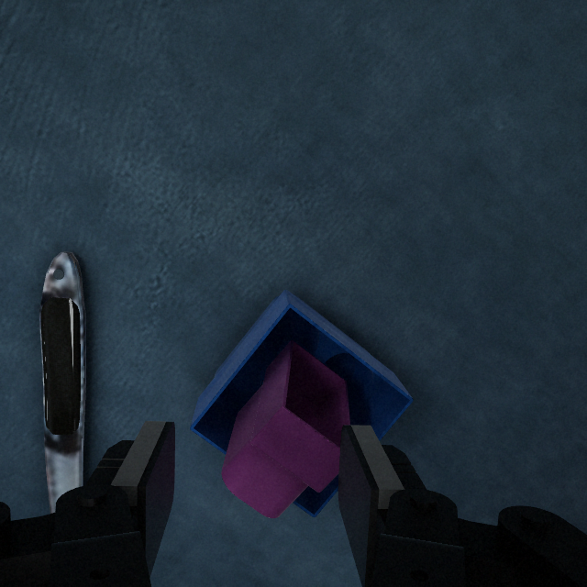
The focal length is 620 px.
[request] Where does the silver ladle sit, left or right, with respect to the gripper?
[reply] Left.
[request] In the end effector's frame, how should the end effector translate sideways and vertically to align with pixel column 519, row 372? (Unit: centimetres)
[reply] Right 12.7 centimetres, then down 2.1 centimetres.
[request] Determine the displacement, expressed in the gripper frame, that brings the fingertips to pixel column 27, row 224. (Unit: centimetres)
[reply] Left 10.3 centimetres, then up 5.2 centimetres, then forward 14.4 centimetres.
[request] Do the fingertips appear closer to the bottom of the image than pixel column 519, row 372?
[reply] Yes.
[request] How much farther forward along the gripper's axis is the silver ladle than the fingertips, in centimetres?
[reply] 13.2 centimetres.
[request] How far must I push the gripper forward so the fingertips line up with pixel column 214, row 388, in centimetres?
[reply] 10.1 centimetres.
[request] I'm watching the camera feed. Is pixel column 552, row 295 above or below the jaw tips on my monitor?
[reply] Above.
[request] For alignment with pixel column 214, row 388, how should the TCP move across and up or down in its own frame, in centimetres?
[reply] Left 1.8 centimetres, then down 1.2 centimetres.
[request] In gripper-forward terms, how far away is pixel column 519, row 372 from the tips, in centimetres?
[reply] 14.4 centimetres.
